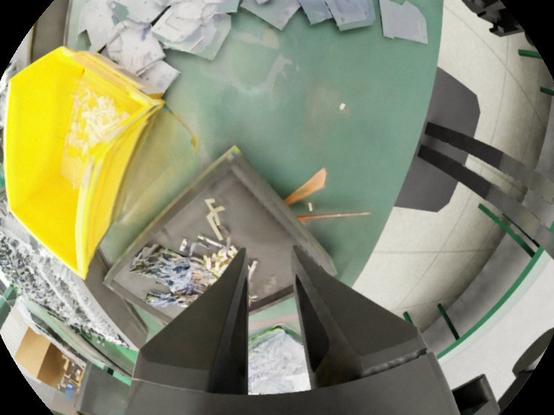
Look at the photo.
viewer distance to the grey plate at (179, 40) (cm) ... 10
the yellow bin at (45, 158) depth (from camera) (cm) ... 10
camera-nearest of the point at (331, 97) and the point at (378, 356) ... point at (378, 356)
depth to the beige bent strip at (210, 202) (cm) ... 14
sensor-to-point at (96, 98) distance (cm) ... 11
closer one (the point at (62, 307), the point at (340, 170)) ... point at (340, 170)
